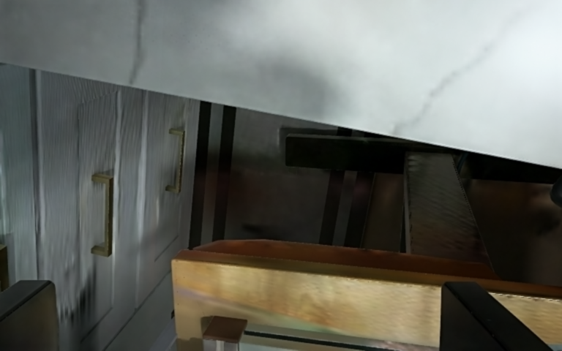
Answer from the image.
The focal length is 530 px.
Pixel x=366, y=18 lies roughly 179 millimetres from the fingertips.
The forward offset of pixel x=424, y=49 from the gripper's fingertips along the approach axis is 143 millimetres.
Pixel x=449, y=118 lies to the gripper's right.
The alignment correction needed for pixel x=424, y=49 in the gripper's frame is 78 millimetres right and 76 millimetres up.
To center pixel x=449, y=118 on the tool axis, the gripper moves 93 millimetres right and 42 millimetres up.
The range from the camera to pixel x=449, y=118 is 271 millimetres.
